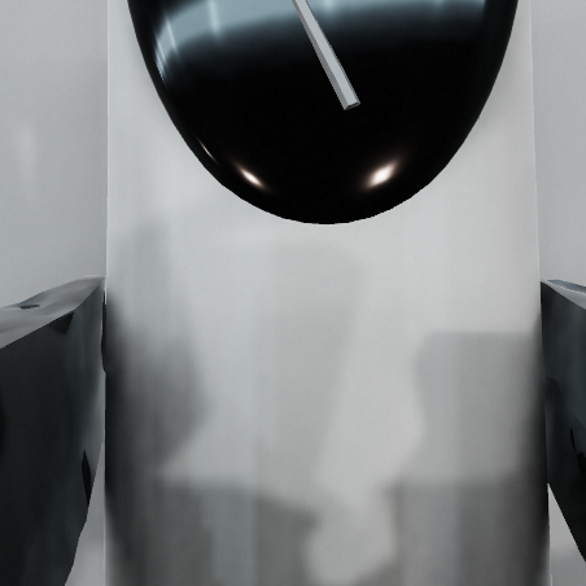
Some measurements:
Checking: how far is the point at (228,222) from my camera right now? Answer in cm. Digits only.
8.0
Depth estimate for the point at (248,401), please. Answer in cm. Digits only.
7.8
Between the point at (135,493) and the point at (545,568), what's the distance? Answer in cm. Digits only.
3.5
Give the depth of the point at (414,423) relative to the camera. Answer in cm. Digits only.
7.8
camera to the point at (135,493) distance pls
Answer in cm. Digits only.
7.9
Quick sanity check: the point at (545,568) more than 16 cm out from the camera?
No
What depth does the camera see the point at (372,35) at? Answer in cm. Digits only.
8.1
